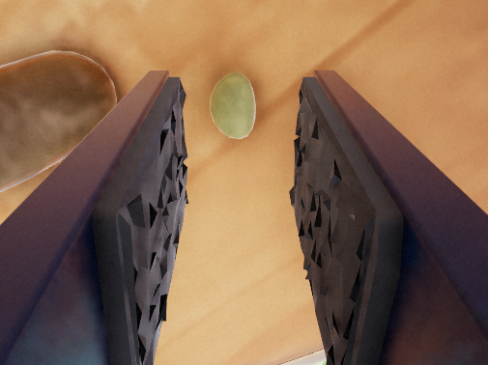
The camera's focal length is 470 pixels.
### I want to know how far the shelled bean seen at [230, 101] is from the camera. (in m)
Close to 0.096 metres.

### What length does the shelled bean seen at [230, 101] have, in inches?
I make the shelled bean seen at [230, 101] about 0.5 inches.

